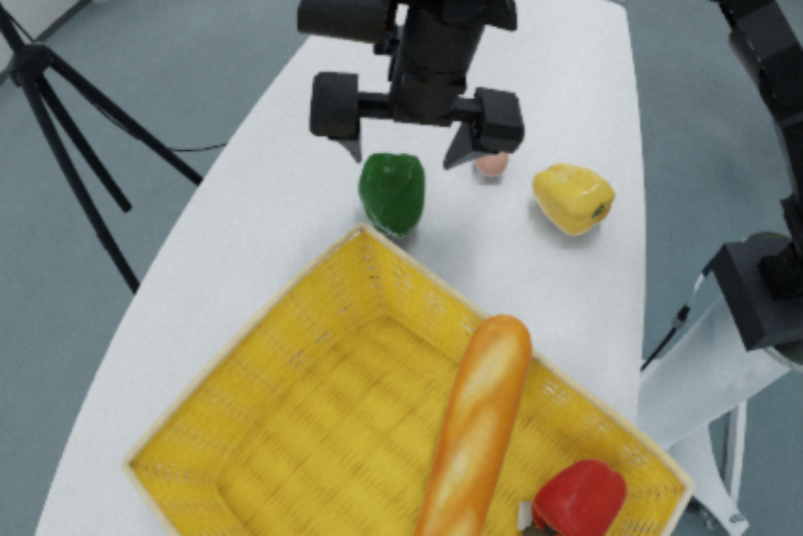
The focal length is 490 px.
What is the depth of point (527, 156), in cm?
60.7
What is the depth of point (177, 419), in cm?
39.7
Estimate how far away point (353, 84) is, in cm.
36.9
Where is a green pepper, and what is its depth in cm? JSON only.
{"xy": [387, 209], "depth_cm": 50.7}
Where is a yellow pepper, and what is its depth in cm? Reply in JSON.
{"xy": [589, 203], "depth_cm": 48.5}
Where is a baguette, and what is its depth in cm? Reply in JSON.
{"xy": [476, 468], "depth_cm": 36.5}
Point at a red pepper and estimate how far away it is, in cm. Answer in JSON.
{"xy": [571, 506], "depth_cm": 33.6}
